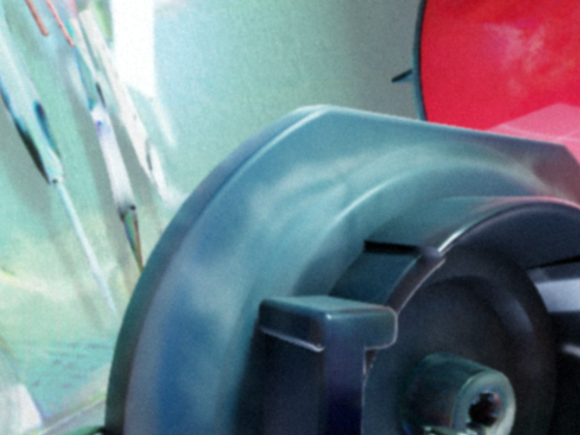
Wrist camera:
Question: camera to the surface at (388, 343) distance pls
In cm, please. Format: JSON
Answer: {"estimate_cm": 8.9}

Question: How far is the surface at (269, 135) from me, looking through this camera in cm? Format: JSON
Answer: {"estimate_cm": 10.9}

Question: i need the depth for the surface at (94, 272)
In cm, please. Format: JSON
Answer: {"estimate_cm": 21.3}

